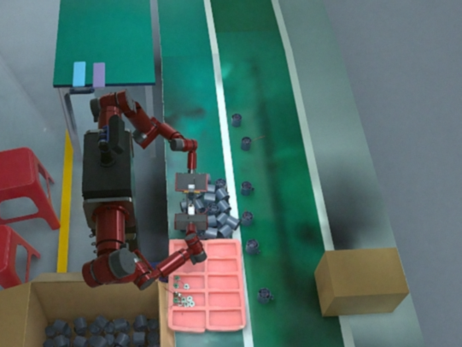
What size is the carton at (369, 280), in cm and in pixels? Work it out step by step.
Real size ≈ 36.5 cm
Edges: (316, 284), (405, 278)
Size in the image = √((405 - 316)² + (284 - 278)²) = 89 px
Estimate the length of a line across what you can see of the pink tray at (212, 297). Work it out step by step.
Real size ≈ 32.9 cm
Edges: (168, 288), (243, 284)
Size in the image = √((243 - 168)² + (288 - 284)²) = 75 px
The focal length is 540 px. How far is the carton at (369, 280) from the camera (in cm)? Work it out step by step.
Depth = focal length · real size / size in the image = 540 · 36.5 / 89 = 221.5 cm
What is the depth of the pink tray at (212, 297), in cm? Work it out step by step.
Depth = focal length · real size / size in the image = 540 · 32.9 / 75 = 236.9 cm
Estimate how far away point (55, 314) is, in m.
2.594
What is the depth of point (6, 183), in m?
3.035
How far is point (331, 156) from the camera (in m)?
2.826
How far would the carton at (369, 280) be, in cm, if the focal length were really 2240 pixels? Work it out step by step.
Depth = focal length · real size / size in the image = 2240 · 36.5 / 89 = 918.7 cm
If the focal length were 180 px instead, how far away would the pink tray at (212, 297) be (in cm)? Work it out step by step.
Depth = focal length · real size / size in the image = 180 · 32.9 / 75 = 79.0 cm
